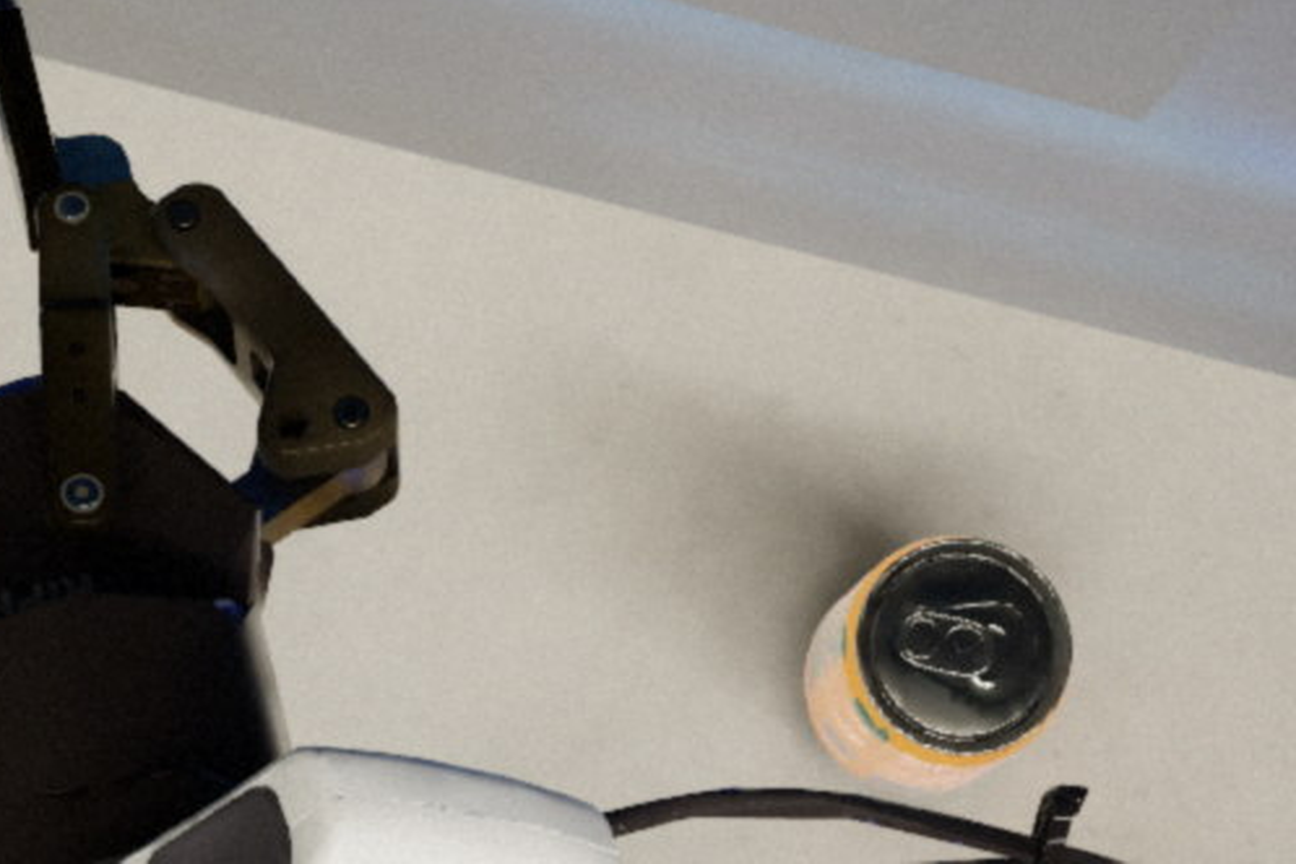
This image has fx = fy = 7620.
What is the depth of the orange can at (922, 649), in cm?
188.1
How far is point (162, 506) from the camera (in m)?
1.260
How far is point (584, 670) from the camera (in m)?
1.988
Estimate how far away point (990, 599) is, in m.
1.894
